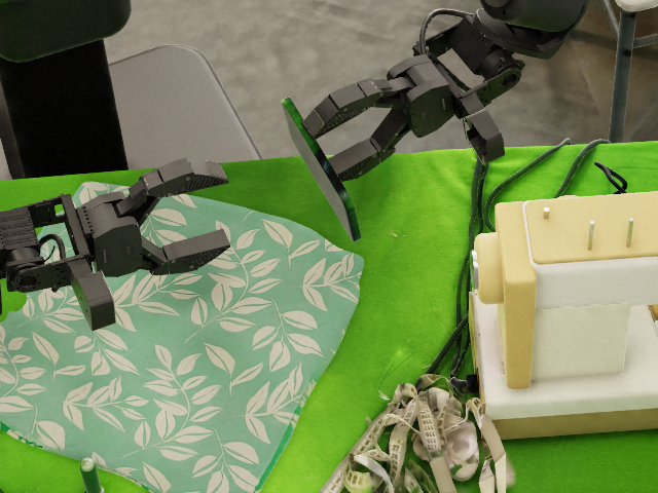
[request] What is the depth value of pixel (61, 164) in feet?
[reply] approximately 9.8 ft
[request] Is the cream measuring tape at (434, 415) in excess of 4.4 ft from the lens? Write 1 for yes and 0 for no.
[reply] 1
[request] Guess how far the black power cord at (476, 177) is from the lens. I need it in feet.
[reply] approximately 8.6 ft
[request] Depth to the black smartphone at (346, 217), please. I need it in feet.
[reply] approximately 7.8 ft
[request] Find the distance between the dark cord at (448, 342) and the camera. I need it in feet.
[reply] approximately 8.1 ft
[request] Pixel (4, 431) is how far from the camera in feet?
[reply] approximately 7.9 ft
[request] Tell me the distance between pixel (482, 301) and the black power cord at (476, 177). I need it in feet.
[reply] approximately 1.3 ft
